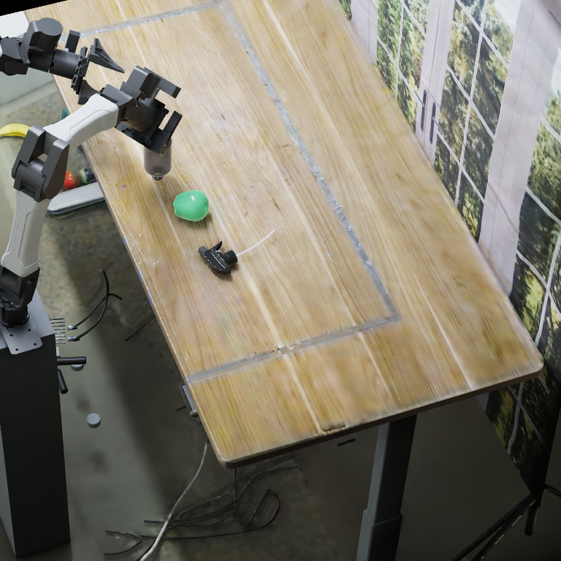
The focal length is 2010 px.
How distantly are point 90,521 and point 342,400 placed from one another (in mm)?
1062

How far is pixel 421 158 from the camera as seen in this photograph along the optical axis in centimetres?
462.3

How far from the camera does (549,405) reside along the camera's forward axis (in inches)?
173.74

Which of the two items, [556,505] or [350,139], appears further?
[556,505]

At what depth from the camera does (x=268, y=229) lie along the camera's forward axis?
4474mm

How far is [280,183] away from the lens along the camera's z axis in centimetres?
455.8

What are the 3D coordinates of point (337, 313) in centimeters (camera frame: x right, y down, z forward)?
(12.4, 7.0, 433.8)

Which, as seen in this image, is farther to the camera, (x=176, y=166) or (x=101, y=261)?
(x=101, y=261)

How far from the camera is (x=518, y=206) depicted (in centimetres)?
421.7

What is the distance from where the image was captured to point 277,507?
5.035m

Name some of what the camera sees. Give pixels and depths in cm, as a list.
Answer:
- green toy apple (189, 205): 442.6 cm
- black spray nozzle (219, 261): 437.7 cm

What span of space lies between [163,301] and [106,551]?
890 millimetres

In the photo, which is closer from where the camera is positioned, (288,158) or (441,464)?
(288,158)

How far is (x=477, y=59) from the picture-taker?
13.876ft

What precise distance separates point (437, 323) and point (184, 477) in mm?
1039

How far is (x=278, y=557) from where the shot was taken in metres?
4.958

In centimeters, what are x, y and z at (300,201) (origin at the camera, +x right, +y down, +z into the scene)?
(4.5, -17.7, 452.7)

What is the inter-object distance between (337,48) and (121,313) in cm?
103.1
